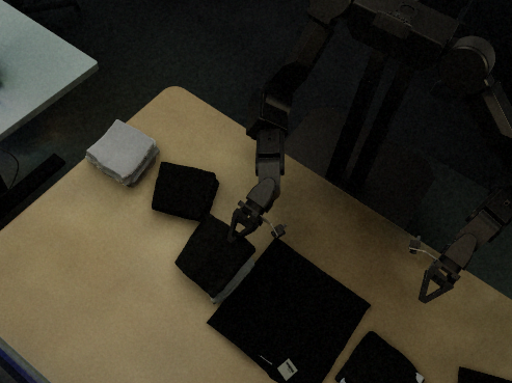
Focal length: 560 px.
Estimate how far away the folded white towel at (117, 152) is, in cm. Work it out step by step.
Actual size ~ 15.7 cm
Edges: (104, 167), (138, 129)
Apparent size = sqrt((138 - 104)**2 + (167 - 129)**2) = 51 px
Depth = focal length * actual size / apparent size = 560 * 15.7 / 51 = 172.4 cm
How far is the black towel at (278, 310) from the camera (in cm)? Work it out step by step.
Actual size ~ 30.9 cm
Edges: (239, 283), (339, 354)
Apparent size = sqrt((339 - 239)**2 + (354 - 283)**2) = 123 px
Depth = focal length * actual size / apparent size = 560 * 30.9 / 123 = 140.7 cm
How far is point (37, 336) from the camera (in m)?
1.396
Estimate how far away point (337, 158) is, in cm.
218.8
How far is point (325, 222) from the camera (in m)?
1.629
